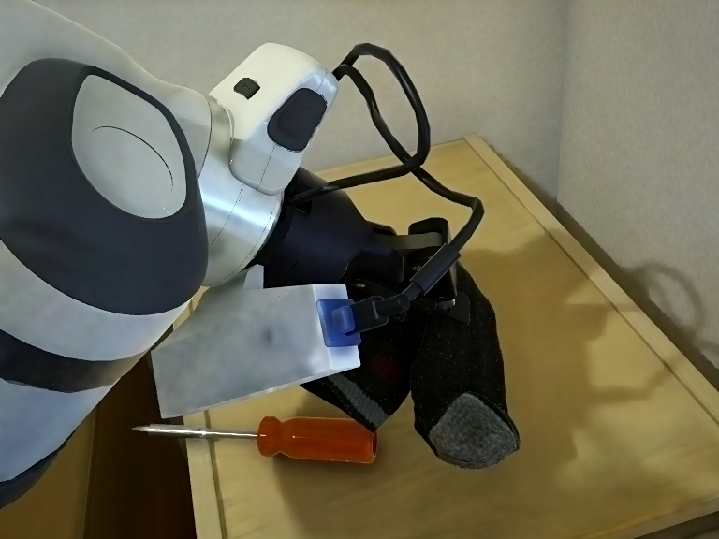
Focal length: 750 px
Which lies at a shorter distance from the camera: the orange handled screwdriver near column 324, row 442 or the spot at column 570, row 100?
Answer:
The orange handled screwdriver near column 324, row 442.
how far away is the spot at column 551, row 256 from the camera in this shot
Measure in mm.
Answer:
Somewhere near 726 millimetres.
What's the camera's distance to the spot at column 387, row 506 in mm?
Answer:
The depth is 520 millimetres.
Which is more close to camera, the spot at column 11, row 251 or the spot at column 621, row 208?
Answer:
The closer one is the spot at column 11, row 251.
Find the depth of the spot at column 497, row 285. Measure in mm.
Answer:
Roughly 699 millimetres.
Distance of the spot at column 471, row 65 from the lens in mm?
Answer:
That's 885 millimetres.
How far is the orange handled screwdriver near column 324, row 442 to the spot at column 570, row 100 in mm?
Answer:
approx 578 millimetres
